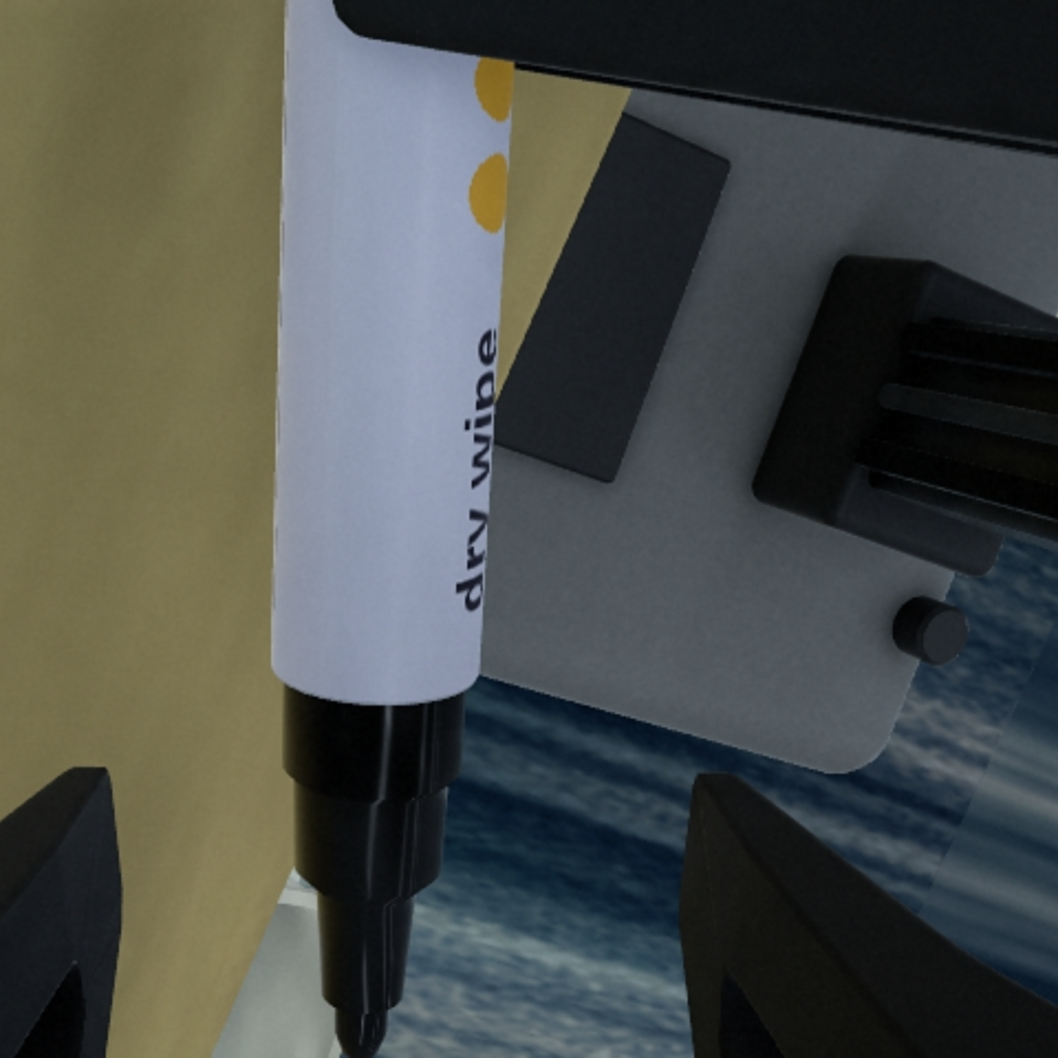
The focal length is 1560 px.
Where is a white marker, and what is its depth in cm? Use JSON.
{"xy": [349, 510], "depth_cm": 11.4}
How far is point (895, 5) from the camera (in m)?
0.090
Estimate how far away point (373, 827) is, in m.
0.122
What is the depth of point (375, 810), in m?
0.122
